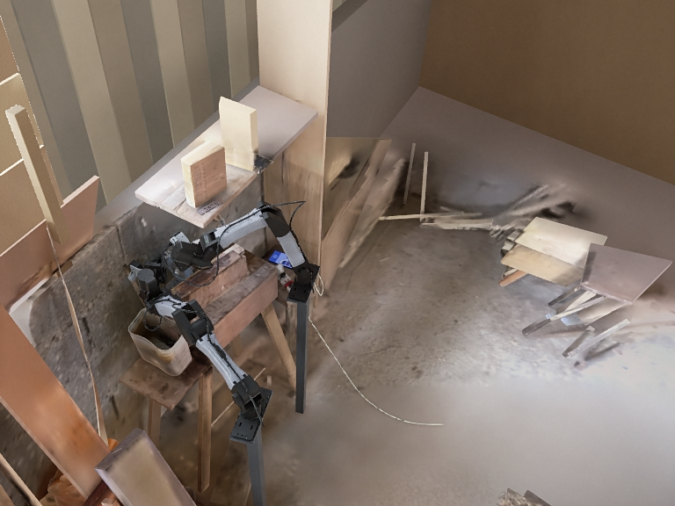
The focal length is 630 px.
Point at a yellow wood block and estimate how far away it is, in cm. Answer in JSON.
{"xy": [205, 162], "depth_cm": 217.9}
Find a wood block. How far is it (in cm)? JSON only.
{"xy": [243, 122], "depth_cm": 229.5}
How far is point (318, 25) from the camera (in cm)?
253.5
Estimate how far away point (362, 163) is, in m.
3.539
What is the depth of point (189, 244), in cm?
220.3
